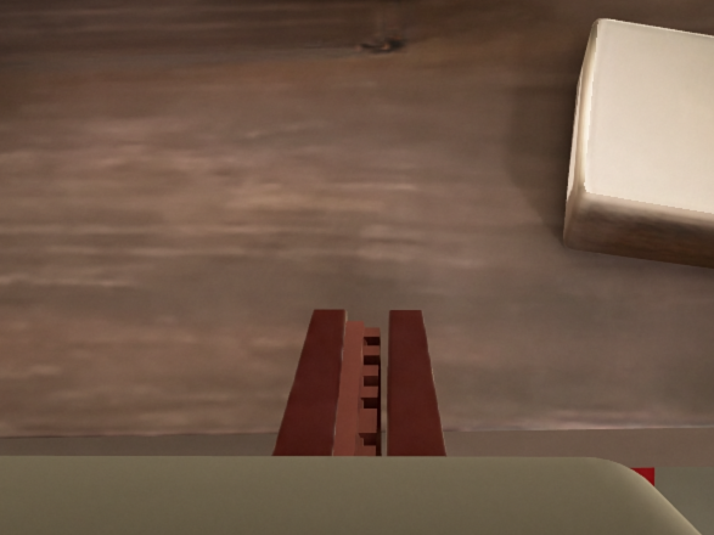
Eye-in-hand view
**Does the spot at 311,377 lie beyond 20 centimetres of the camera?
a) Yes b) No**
b

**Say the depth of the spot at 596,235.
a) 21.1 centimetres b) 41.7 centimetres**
a

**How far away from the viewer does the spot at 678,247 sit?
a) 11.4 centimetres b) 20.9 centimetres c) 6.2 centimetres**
b

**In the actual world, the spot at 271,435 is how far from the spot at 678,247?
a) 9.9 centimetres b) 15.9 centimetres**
a

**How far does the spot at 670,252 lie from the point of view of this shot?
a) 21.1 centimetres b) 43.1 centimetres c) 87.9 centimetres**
a

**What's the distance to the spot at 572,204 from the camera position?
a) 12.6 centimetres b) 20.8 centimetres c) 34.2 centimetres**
b

